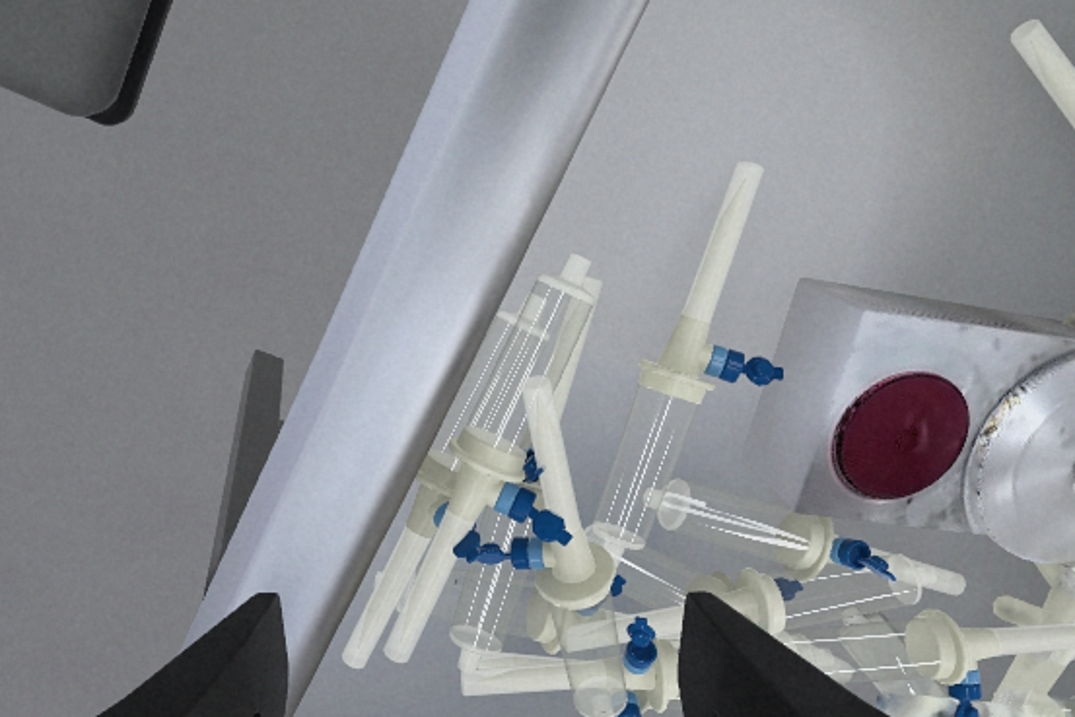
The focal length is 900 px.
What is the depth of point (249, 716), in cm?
9.7
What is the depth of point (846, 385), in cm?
19.6
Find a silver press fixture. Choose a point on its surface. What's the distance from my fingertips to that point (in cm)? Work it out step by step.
Where the fingertips would meet: at (481, 631), depth ≈ 11.5 cm
Silver press fixture: at (967, 405), depth ≈ 19.9 cm
Ahead = object depth - fingertip depth = 19.9 - 11.5 = 8.4 cm
Right of the fingertips ≈ 11.2 cm
Down from the fingertips ≈ -2.7 cm
Distance = √(ahead² + right² + down²) = √(8.4² + 11.2² + (-2.7)²) = 14.3 cm
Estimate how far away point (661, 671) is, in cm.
22.5
